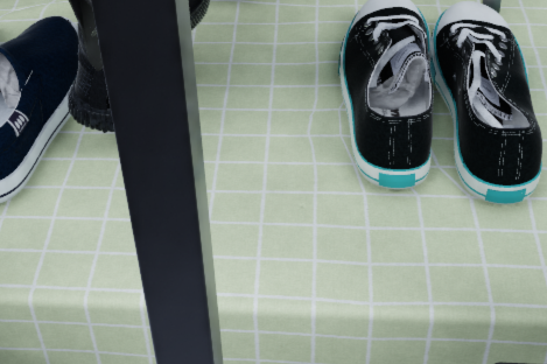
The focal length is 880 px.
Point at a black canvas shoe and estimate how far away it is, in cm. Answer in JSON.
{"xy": [476, 92], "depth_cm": 82.0}
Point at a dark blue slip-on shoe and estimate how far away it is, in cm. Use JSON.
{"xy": [26, 104], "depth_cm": 84.4}
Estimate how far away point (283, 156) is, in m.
0.854
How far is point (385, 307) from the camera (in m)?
0.712
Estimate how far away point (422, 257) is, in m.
0.749
